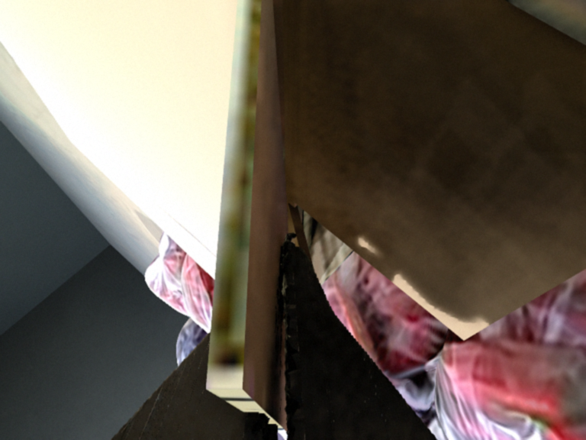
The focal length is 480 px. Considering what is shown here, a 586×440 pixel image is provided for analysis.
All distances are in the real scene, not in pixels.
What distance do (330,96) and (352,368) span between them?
2.29 inches

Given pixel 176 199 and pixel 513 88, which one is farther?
pixel 176 199

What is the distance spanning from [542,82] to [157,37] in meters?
0.10

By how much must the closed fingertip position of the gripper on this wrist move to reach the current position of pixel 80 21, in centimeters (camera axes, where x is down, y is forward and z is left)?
(-8.1, 4.6, 7.4)

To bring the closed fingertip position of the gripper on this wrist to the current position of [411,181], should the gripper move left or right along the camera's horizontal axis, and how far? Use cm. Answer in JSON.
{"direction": "right", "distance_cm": 2.8}

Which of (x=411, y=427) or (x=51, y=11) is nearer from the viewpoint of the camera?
(x=411, y=427)

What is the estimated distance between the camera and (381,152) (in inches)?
4.16

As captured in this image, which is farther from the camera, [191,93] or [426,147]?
[191,93]

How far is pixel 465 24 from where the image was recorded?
0.223 feet

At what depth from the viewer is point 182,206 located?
0.28m

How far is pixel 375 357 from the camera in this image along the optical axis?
0.50 meters

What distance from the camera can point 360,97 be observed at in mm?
97

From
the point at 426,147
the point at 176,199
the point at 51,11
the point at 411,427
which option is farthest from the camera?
the point at 176,199

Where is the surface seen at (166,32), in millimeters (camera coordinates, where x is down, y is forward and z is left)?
(-48, 125, 33)

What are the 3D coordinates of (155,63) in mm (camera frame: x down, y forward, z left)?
(-48, 147, 42)

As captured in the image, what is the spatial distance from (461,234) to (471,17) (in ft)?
0.17

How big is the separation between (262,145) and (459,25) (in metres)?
0.03

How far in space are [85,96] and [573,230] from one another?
0.24 metres

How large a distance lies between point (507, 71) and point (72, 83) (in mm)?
244

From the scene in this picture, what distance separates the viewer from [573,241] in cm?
8.3

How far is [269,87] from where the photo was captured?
7.6 centimetres

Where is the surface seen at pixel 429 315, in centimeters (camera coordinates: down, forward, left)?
(10.2, 51.4, -14.5)

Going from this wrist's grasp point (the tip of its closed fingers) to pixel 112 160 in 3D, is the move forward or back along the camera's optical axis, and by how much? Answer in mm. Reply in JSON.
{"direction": "forward", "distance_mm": 209}

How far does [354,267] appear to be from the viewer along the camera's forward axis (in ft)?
1.85

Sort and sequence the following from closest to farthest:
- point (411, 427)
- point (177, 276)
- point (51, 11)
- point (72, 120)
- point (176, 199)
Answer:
point (411, 427) → point (51, 11) → point (176, 199) → point (72, 120) → point (177, 276)

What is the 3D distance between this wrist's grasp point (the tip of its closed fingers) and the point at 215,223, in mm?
124

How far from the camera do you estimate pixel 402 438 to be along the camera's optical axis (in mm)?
61
